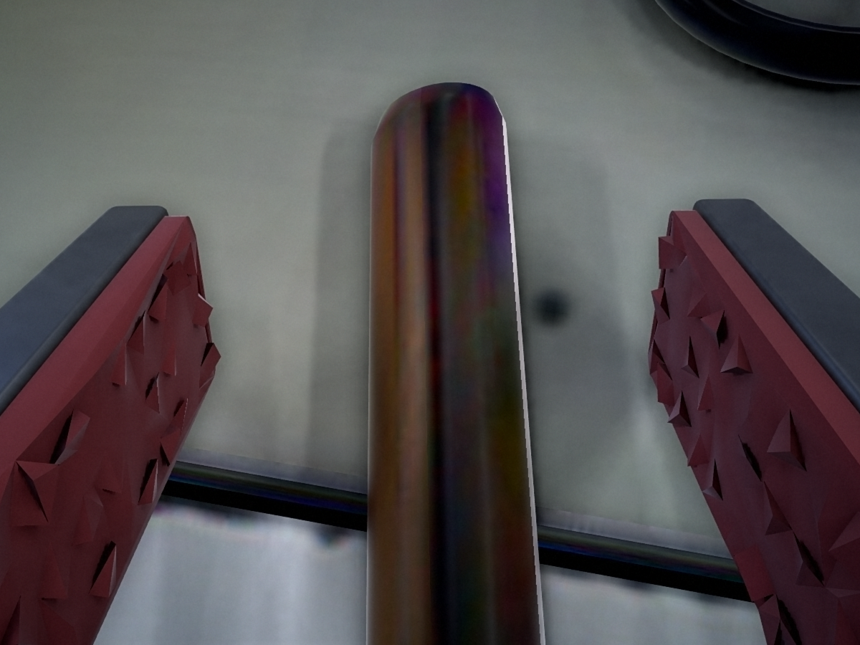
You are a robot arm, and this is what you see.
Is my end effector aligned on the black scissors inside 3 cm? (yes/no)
no
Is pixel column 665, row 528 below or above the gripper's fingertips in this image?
below
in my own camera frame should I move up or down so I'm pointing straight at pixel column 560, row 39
up
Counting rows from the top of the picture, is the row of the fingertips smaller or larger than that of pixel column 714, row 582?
smaller
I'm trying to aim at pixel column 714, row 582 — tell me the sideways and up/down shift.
right 4.0 cm; down 5.2 cm
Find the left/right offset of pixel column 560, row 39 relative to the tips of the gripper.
right 1.6 cm
